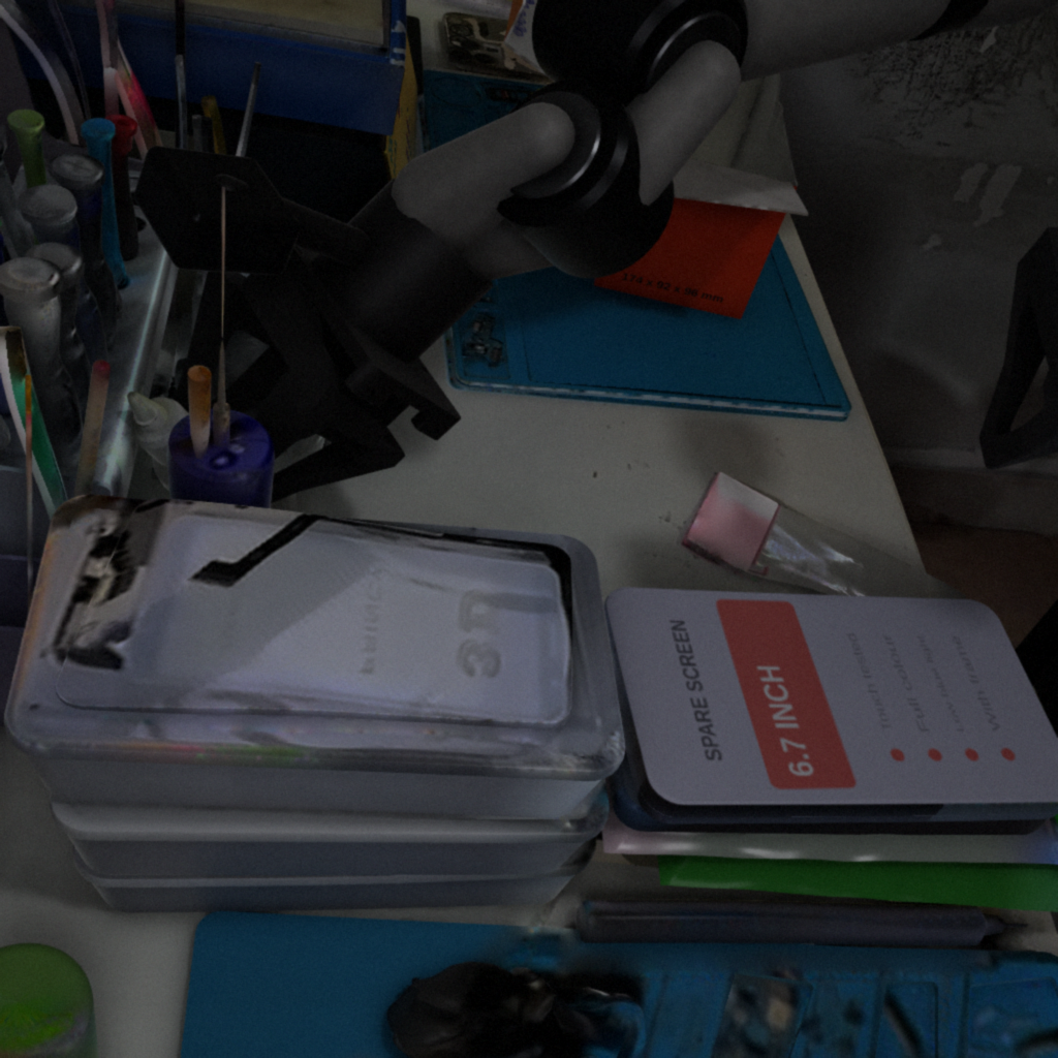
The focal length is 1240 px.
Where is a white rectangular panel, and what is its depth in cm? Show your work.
Location: (383, 636)
Opposite edges: (89, 602), (572, 622)
Apparent span = √((572 − 89)² + (622 − 602)²) = 483 px
Physical span ≈ 15.5 cm
Distance from the camera = focal length × physical span ÷ apparent span = 1240 × 15.5 ÷ 483 = 39.8 cm
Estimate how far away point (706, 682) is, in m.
0.441
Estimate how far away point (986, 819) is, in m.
0.443
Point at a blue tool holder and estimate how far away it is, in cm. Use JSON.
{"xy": [230, 442], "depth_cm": 43.2}
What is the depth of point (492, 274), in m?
0.491
